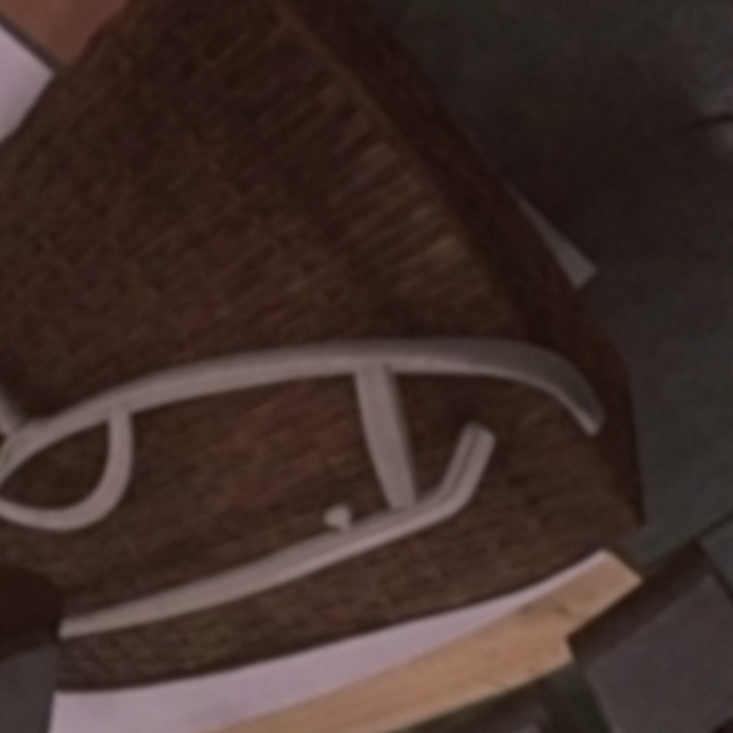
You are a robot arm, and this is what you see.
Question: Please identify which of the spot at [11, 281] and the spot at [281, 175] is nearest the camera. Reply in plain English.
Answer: The spot at [281, 175], by the look of it.

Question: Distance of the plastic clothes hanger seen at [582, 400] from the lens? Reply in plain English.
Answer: 19.0 cm or so.

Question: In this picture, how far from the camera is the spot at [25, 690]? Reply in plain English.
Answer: About 7.7 cm.

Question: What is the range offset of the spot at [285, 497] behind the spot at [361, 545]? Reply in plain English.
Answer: Roughly 3.6 cm farther from the camera.

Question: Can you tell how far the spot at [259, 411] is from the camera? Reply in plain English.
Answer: 25.1 cm, roughly.

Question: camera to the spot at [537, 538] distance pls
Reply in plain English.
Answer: 24.8 cm from the camera.

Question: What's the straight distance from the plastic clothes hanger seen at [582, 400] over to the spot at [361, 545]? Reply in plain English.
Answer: About 9.0 cm.

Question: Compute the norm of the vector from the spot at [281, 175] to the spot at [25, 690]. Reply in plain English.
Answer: Just about 16.7 cm.

